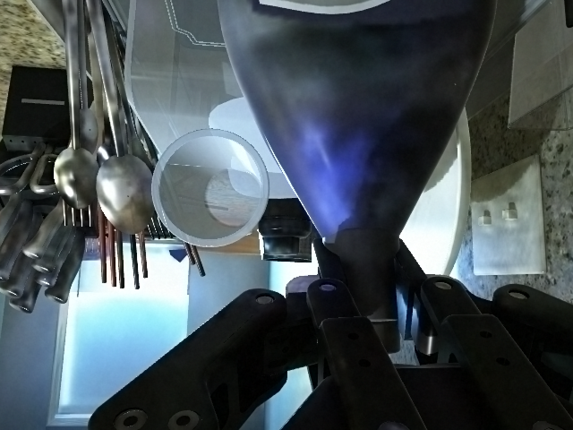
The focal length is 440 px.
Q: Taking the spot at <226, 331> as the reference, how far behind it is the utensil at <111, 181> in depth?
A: 23.0 centimeters
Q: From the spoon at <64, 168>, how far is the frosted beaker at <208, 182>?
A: 11.0 centimeters
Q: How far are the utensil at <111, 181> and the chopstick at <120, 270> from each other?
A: 13.6 centimeters
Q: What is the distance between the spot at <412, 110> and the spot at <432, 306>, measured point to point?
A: 6.8 centimeters
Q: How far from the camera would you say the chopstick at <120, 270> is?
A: 43.9 centimeters
